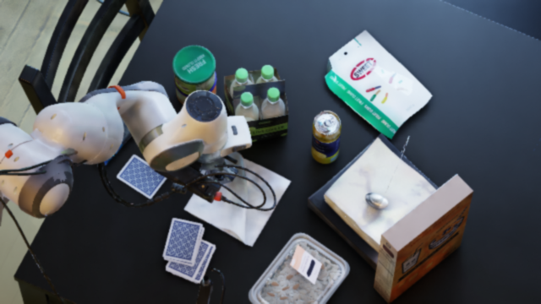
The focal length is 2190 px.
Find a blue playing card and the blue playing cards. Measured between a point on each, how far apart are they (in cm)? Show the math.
Blue playing card: at (150, 183), depth ≈ 451.5 cm
Blue playing cards: at (182, 249), depth ≈ 444.6 cm
Difference across the image ≈ 14.9 cm
Depth difference = 451.5 − 444.6 = 6.9 cm
Distance = √(difference across the image² + depth difference²) = √(14.9² + 6.9²) = 16.4 cm
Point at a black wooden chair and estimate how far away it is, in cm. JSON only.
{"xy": [40, 100], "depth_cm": 433.9}
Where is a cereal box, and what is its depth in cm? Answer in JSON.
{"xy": [445, 229], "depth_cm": 427.7}
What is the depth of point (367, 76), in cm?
460.7
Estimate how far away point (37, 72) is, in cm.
429.8
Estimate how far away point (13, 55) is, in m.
5.466
